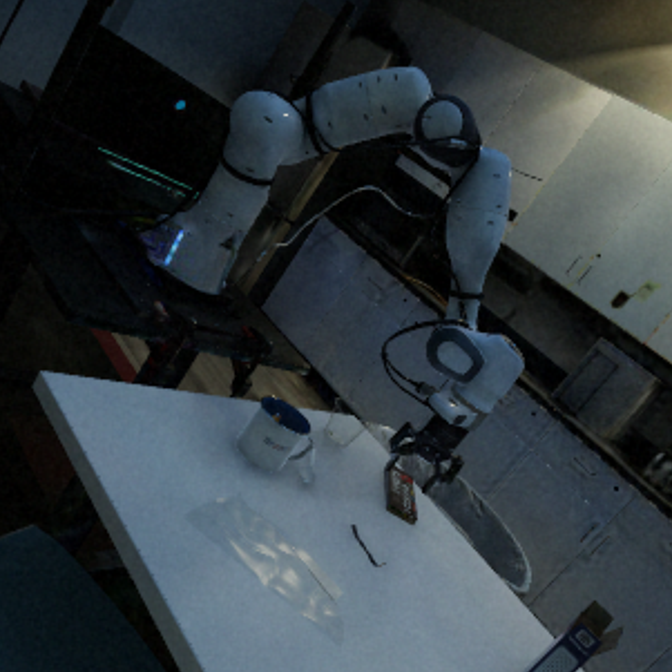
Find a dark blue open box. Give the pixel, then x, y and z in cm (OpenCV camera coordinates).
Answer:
[583,646], at (35.1, 44.0, 83.9)

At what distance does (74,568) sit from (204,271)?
58.7 centimetres

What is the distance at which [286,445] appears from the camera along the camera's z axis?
1.008 metres

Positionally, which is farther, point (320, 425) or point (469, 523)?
point (469, 523)

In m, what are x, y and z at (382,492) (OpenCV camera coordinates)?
(0.094, 0.312, 1.219)

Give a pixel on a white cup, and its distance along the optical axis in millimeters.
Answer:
(269, 438), 998 millimeters

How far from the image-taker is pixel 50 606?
35.15 inches

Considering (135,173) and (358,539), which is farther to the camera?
(135,173)

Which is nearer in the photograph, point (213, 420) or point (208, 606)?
point (208, 606)

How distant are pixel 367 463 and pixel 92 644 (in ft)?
2.005

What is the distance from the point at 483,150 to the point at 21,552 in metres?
0.992

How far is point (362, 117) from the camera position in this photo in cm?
115.2

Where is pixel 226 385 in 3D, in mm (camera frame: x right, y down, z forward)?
(-512, 239, 2974)

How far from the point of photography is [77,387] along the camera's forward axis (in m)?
0.915

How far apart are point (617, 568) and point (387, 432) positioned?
145.8cm

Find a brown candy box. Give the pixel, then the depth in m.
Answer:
(402,487), 1.240 m

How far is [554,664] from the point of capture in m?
0.857

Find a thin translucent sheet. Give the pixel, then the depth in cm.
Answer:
(289, 568), 83.2 cm

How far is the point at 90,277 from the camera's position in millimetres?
1132

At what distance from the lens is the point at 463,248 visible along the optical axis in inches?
45.09

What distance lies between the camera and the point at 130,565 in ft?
2.326
